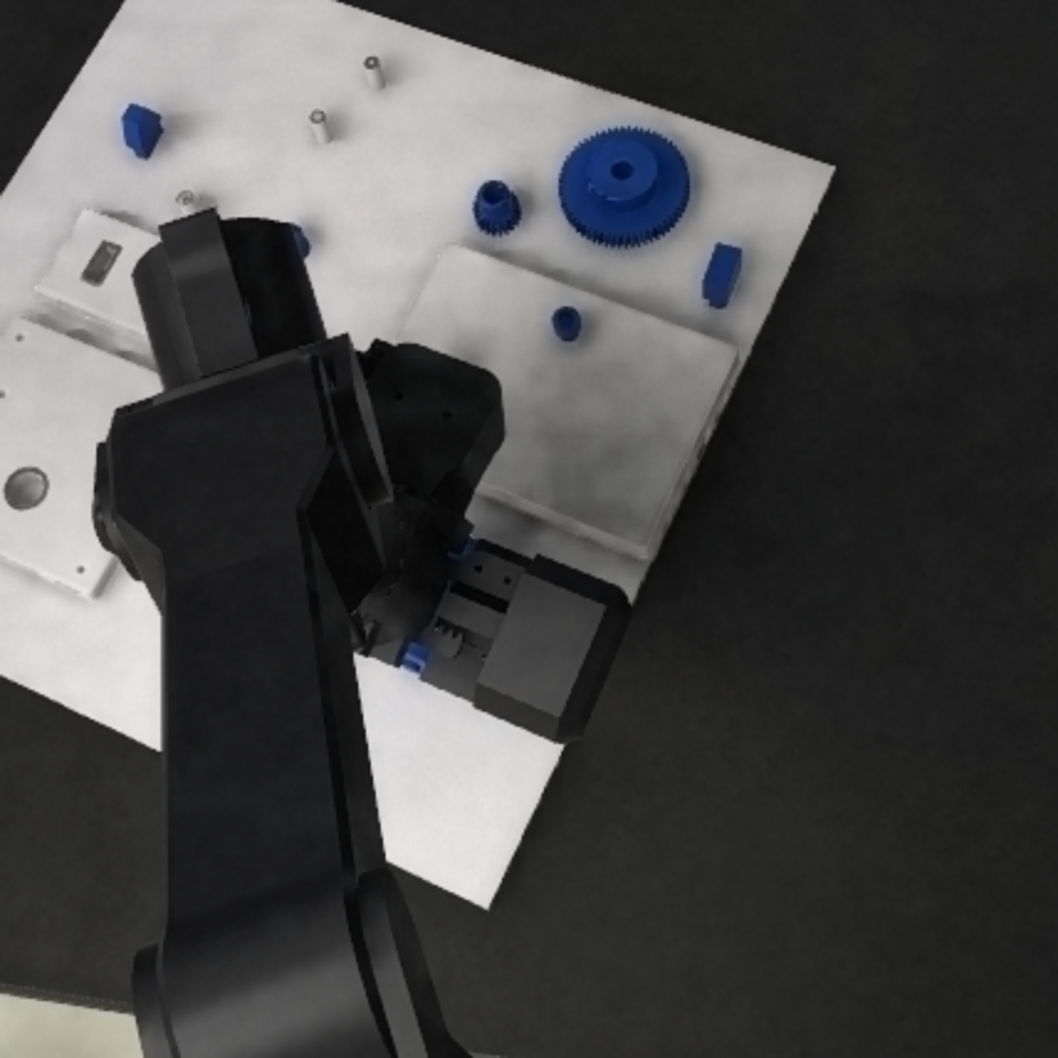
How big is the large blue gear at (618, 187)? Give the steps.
Real size ~ 6.2 cm
Edge pixels: (559, 187), (689, 187)
Size in pixels = 689 - 559 = 130 px
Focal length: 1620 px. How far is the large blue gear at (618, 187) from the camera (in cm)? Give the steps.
Distance = focal length * real size / size in pixels = 1620 * 6.2 / 130 = 77.3 cm
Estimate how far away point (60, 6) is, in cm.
87.4
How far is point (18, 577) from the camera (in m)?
0.752
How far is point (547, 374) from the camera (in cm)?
74.0
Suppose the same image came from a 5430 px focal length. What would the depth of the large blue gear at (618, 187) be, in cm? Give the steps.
Distance = focal length * real size / size in pixels = 5430 * 6.2 / 130 = 259.0 cm
